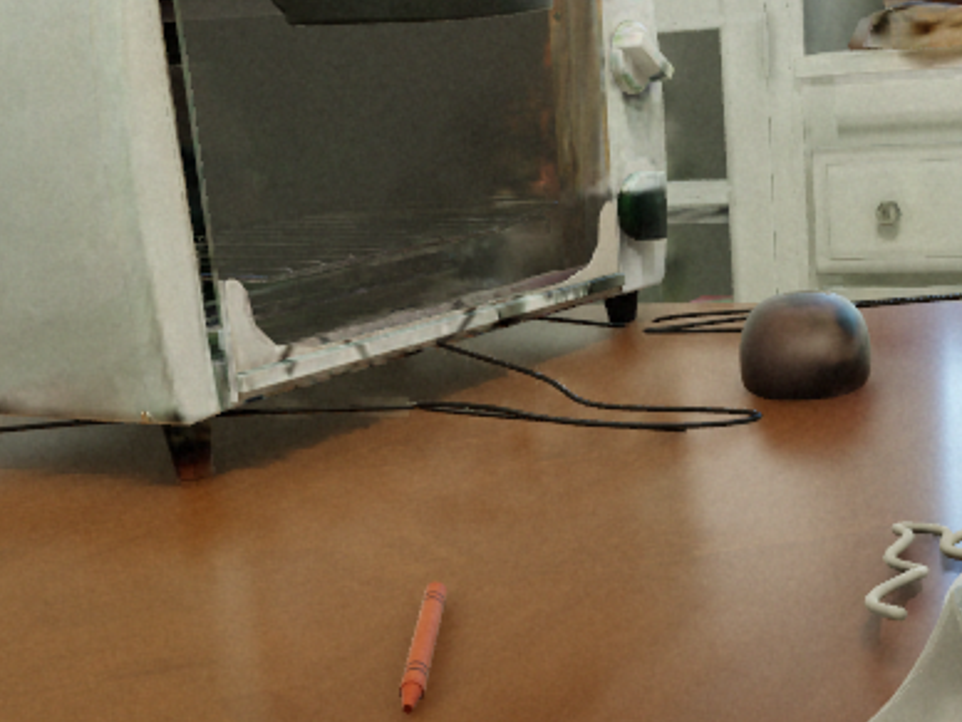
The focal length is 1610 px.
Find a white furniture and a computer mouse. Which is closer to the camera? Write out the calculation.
White furniture: at (938, 224), depth ≈ 188.3 cm
Computer mouse: at (802, 358), depth ≈ 68.6 cm
Comparison: 68.6 < 188.3
Closer: computer mouse
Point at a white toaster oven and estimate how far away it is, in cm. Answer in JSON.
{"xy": [11, 164], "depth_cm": 62.7}
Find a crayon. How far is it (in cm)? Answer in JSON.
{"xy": [412, 681], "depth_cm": 41.8}
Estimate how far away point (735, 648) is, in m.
0.434
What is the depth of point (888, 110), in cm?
191.2
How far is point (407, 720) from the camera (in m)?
0.407
